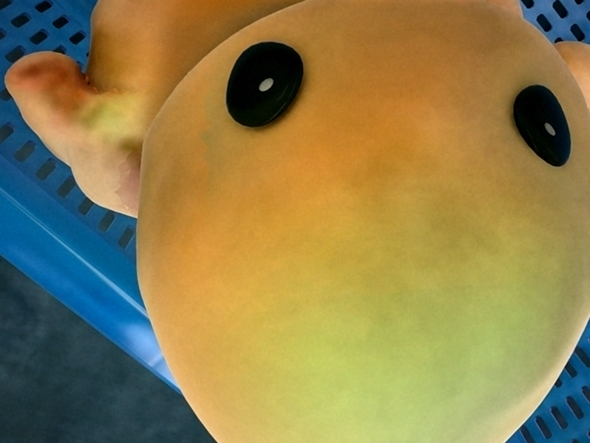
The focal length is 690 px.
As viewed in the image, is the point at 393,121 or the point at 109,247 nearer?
the point at 393,121

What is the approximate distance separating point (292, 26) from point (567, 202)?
5.6cm

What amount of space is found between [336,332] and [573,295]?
0.138 ft

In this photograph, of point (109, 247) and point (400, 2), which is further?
point (109, 247)

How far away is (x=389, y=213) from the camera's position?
9.9 cm

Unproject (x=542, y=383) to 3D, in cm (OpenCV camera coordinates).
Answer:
(4.2, 2.7, 11.7)

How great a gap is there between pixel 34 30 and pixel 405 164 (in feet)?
0.58

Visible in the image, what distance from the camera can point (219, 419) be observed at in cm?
11.9

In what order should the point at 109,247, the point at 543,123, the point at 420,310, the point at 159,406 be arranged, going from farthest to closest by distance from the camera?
the point at 159,406 > the point at 109,247 > the point at 543,123 > the point at 420,310

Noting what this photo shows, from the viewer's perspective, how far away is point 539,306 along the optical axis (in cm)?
10.7

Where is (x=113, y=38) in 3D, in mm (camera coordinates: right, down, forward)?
(-47, -47, 177)

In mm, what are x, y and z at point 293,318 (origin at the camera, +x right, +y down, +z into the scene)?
(0, 14, 101)

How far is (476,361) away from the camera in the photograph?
103 millimetres

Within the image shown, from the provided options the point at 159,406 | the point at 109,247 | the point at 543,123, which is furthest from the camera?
the point at 159,406

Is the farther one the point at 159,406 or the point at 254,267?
the point at 159,406

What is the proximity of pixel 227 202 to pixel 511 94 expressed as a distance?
0.05m

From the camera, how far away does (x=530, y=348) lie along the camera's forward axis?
0.11m

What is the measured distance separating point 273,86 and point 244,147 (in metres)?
0.01

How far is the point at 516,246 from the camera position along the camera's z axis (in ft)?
0.34

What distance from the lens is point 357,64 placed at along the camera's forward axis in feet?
0.37

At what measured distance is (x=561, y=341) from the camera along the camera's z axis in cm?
11.4

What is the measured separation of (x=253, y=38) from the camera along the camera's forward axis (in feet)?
0.40
